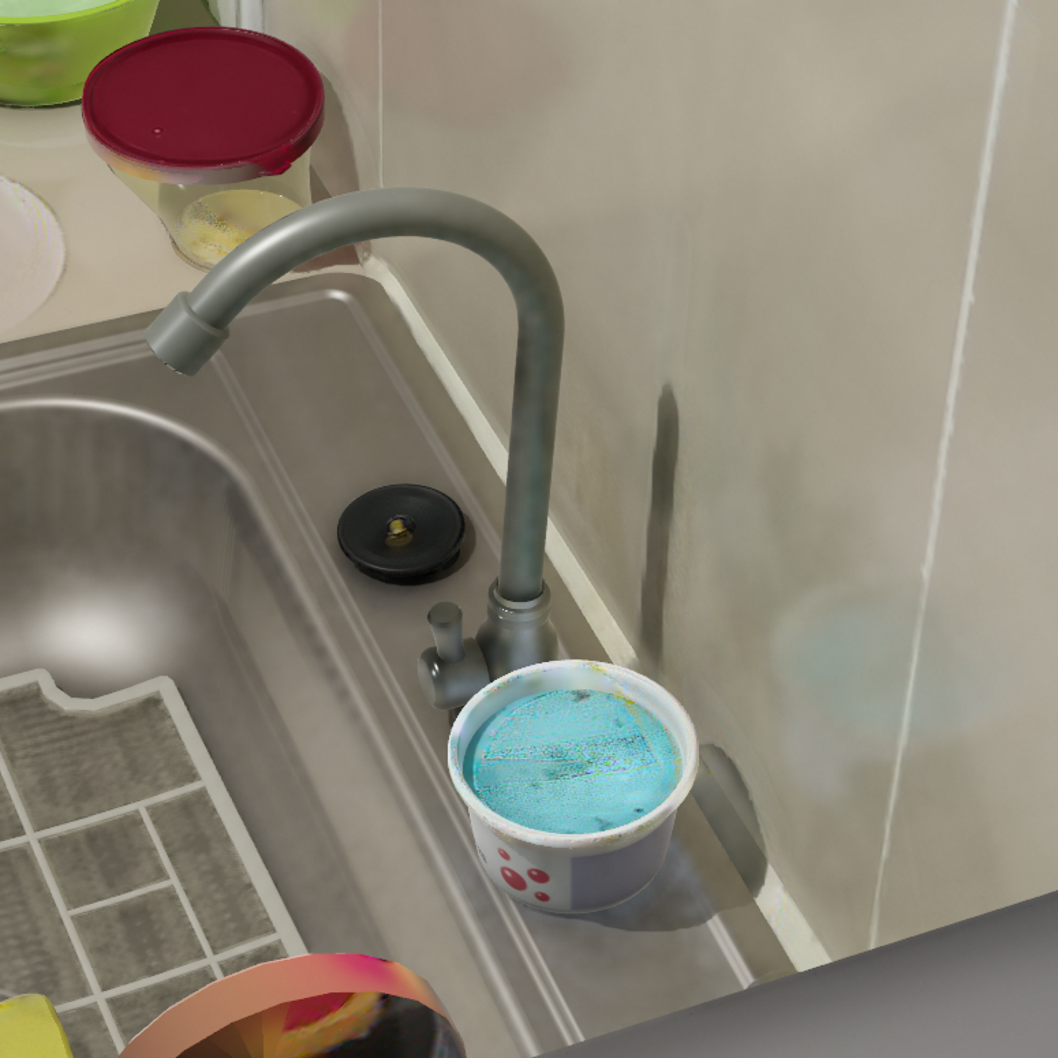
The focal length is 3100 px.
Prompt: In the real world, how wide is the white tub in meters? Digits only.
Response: 0.09

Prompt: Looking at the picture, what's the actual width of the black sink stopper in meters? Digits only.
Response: 0.06

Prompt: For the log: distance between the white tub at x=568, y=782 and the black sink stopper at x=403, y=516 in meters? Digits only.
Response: 0.21

